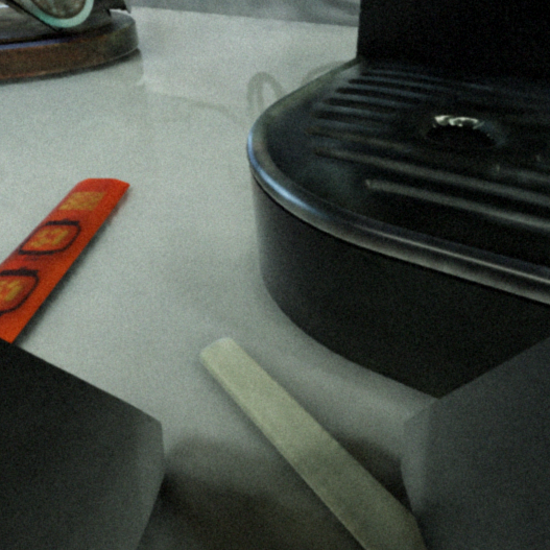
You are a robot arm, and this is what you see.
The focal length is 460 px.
Q: Of the surface at (460,429) and the red packet at (44,247), which sits deeper in the scene? Return JSON.
A: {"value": "red packet at (44,247)"}
Q: Give the depth of the surface at (250,157) relative to the camera. In cm, please. Return JSON.
A: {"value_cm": 11.8}
Q: What's the 3D distance the disposable knife at (371,499) to the surface at (460,429) (cm)? Return JSON.
A: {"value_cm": 3.1}
